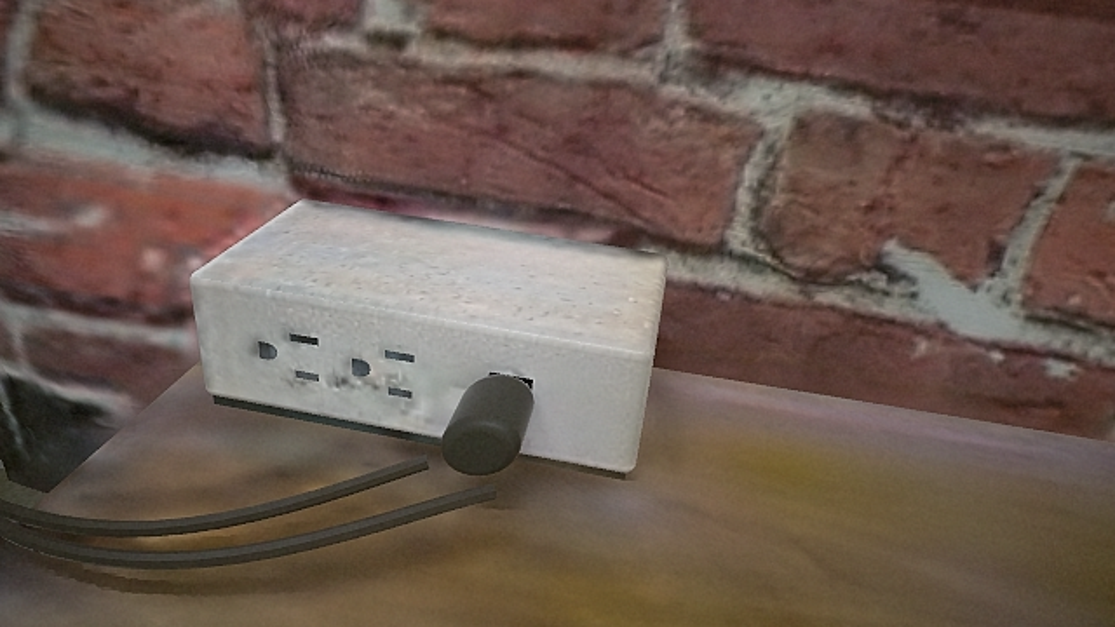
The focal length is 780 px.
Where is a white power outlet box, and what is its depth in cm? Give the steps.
Pixel: (391, 319)
Edge pixels: (191, 291), (651, 368)
Size in the image = sqrt((651 - 191)**2 + (368 - 291)**2) = 466 px
Real size ~ 13.6 cm
Depth = focal length * real size / size in the image = 780 * 13.6 / 466 = 22.8 cm
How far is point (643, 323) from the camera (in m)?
0.225
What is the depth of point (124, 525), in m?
0.189
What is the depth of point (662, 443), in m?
0.252
